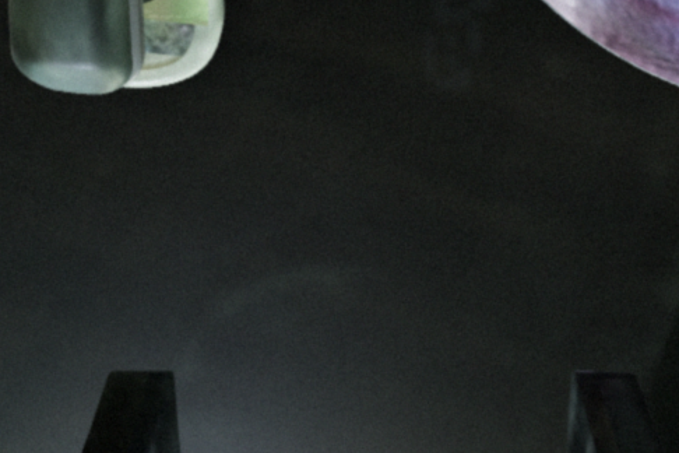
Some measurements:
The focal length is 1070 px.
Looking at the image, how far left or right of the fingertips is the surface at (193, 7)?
Left 3.3 centimeters
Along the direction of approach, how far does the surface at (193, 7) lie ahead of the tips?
Approximately 8.0 centimeters
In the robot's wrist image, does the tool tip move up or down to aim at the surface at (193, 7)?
Up
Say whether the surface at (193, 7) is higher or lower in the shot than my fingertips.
Higher
